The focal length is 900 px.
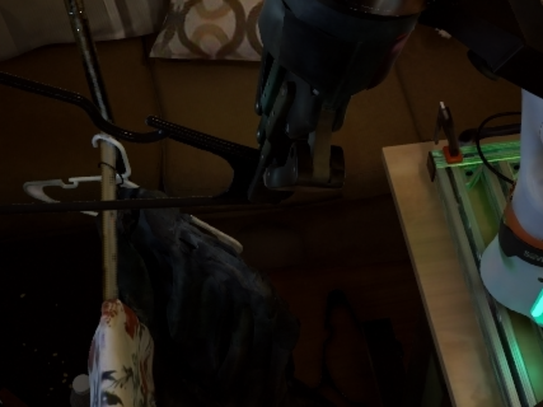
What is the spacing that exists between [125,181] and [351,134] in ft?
2.083

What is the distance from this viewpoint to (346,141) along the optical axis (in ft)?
6.265

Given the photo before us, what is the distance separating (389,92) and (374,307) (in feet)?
1.731

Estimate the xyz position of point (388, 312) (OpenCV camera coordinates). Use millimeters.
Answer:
(280, 260, 2162)

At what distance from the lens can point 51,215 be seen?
1871 mm

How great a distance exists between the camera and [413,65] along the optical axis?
2.028 meters

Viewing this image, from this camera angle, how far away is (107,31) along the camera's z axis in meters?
2.066

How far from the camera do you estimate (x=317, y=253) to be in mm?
2167

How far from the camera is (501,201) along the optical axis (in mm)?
1412

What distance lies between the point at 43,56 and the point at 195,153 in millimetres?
487

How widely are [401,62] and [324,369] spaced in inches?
28.38

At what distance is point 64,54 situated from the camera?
208.1 centimetres

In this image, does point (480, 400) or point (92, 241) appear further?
point (92, 241)

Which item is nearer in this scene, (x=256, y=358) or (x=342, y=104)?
(x=342, y=104)

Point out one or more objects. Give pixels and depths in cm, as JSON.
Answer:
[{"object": "white floral cloth", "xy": [132, 386], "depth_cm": 117.5}, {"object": "white coat hanger", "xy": [37, 190], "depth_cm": 157.4}]

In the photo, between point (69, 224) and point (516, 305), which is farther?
point (69, 224)

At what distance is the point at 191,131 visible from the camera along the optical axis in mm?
514

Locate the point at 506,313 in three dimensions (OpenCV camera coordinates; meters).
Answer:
(0.337, 0.158, 1.296)
